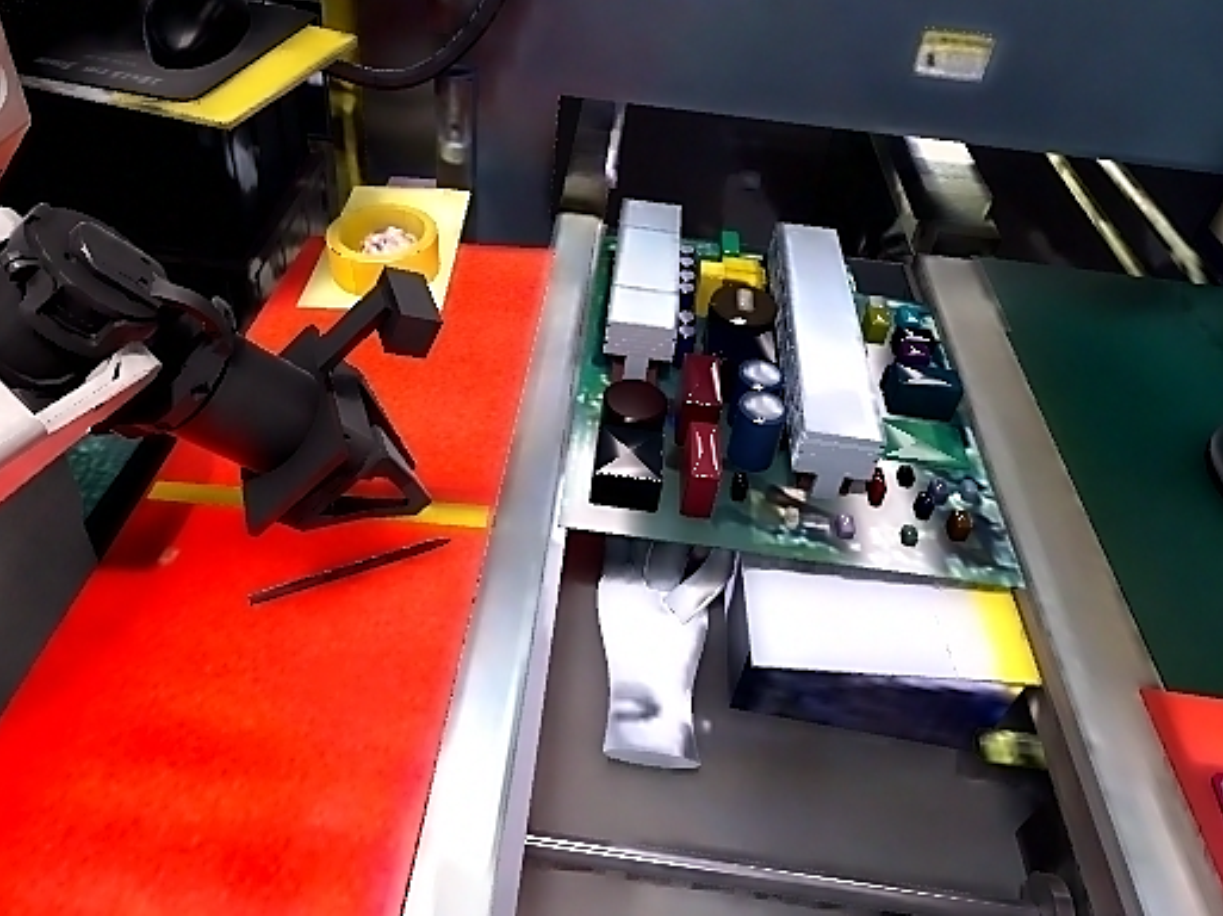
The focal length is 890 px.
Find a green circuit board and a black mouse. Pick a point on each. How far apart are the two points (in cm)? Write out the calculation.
Green circuit board: at (699, 440), depth ≈ 63.1 cm
Black mouse: at (187, 39), depth ≈ 59.9 cm
Difference across the image ≈ 44.2 cm
Depth difference = 63.1 - 59.9 = 3.2 cm
Straight-line distance = √(difference across the image² + depth difference²) = √(44.2² + 3.2²) = 44.3 cm
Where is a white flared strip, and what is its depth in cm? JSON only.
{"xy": [659, 728], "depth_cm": 59.8}
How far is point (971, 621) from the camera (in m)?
0.600
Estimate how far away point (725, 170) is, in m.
1.915
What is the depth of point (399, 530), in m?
0.592
